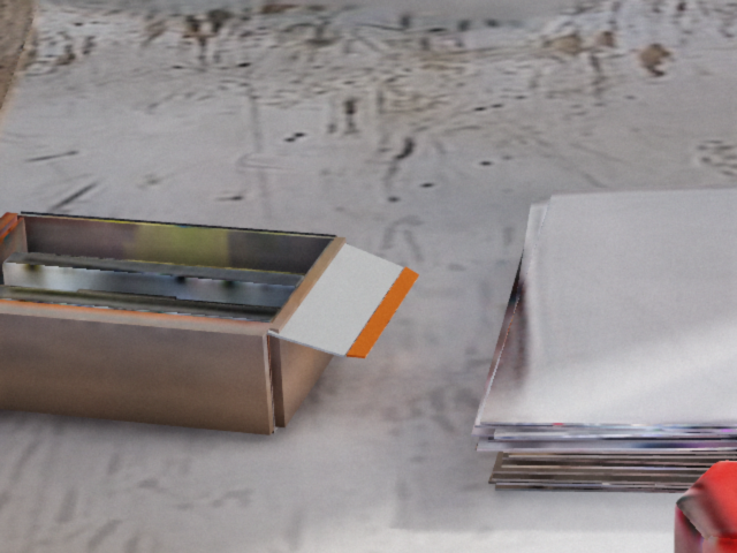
Tell me how far into the scene the spot at (247,350) sits, measured from the camera. Round it.
0.52 m from the camera.
Find the distance between the spot at (184,416) and the camera. Round it.
The depth is 0.53 m.
Let me know the depth of the spot at (691,303). Round it.
Approximately 0.54 m.
Check whether the distance from the camera to the spot at (67,342) exceeds 1 m. Yes or no?
no
How far from the camera would you say the spot at (89,286) is? Round it.
Depth: 0.56 m.
So how far away from us is the spot at (143,287) in this picture? Round it.
Close to 0.56 m.
Camera distance of the spot at (129,401)? Round it.
Estimated at 0.53 m.
